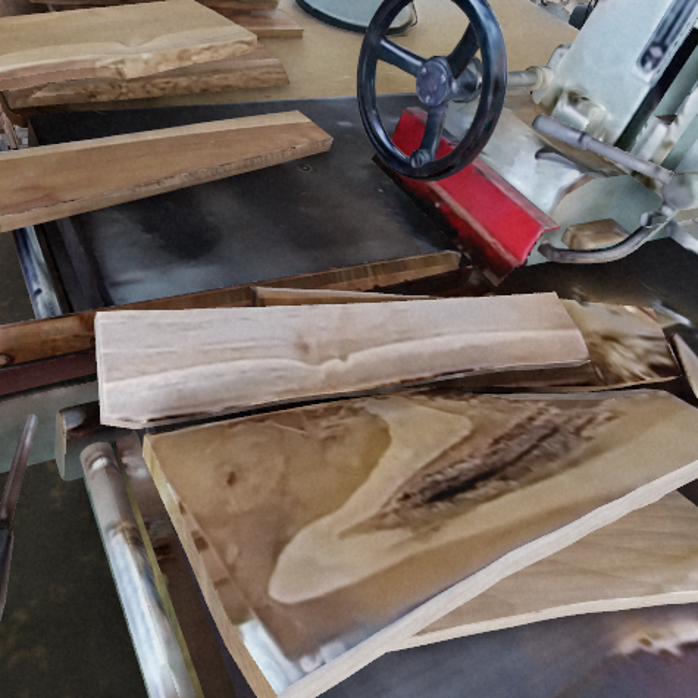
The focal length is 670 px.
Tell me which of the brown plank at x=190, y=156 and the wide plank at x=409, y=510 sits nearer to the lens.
The wide plank.

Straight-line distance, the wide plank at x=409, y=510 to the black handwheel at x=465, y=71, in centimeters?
49.0 cm.

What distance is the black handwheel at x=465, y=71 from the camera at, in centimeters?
74.1 cm.

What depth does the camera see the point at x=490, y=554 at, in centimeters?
48.2 cm.

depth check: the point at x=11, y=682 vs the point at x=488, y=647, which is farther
The point at x=11, y=682.

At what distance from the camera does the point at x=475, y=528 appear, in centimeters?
49.9 cm.

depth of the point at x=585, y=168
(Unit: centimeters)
78.4 cm.

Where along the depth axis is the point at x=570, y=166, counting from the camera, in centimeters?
77.8 cm.

